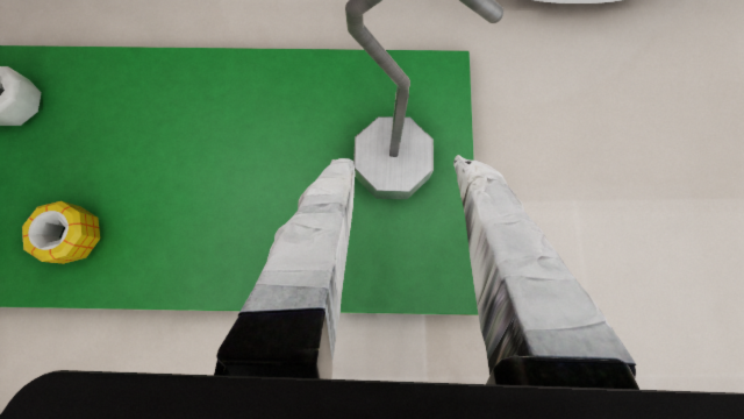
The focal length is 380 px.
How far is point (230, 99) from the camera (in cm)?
21.8
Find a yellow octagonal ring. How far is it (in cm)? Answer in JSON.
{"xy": [81, 234], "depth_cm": 18.7}
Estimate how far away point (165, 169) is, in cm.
20.9
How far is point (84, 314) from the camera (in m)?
0.20
